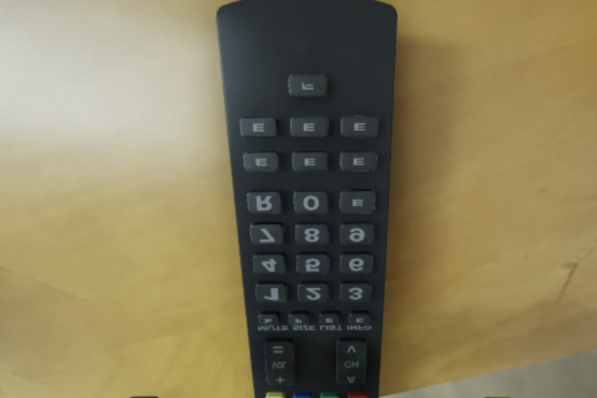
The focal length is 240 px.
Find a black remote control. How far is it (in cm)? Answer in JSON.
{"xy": [325, 159], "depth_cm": 6.9}
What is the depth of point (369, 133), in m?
0.067
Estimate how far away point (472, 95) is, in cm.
9.1
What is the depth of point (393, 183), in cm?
9.9
